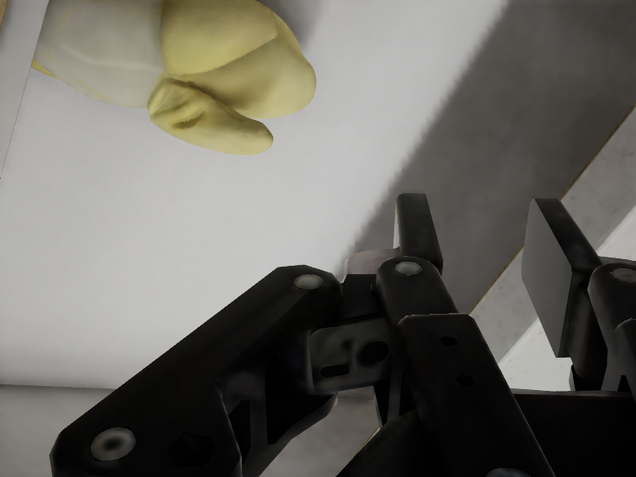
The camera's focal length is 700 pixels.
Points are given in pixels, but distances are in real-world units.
distance from the spot at pixel (589, 60) to the spot at pixel (498, 209)? Tell me briefly.
It's about 113mm.
Depth of the spot at pixel (358, 182) from the viewer? Tell me briefly.
Somewhere near 424mm.
Let me know the depth of the spot at pixel (589, 60). Tell me briefly.
419mm from the camera.
Please tell me whether the spot at pixel (498, 209) or the spot at pixel (457, 339) is farther from the camera. Tell me briefly.
The spot at pixel (498, 209) is the more distant one.
Figure out whether the spot at pixel (498, 4) or the spot at pixel (342, 402) is nearer the camera. Tell me briefly.
The spot at pixel (498, 4) is nearer.
Looking at this photo, what's the depth of the spot at pixel (592, 12)? Tell me briefly.
It's roughly 396mm from the lens.
